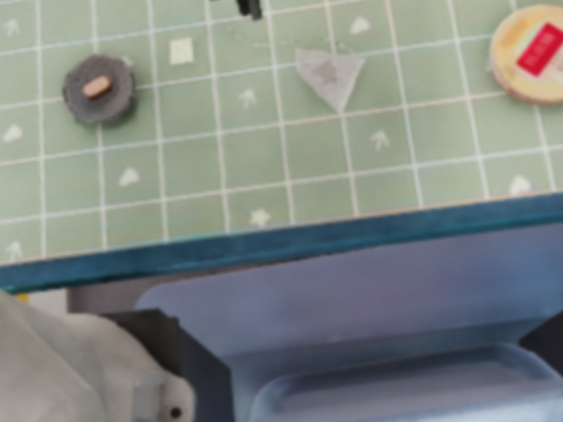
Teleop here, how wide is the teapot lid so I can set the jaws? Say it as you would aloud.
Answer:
Sixty millimetres
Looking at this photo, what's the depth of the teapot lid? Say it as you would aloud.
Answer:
Six hundred fifty-eight millimetres
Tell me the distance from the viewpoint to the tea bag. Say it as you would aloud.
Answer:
Six hundred thirty-six millimetres
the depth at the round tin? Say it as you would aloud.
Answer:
Six hundred twenty millimetres
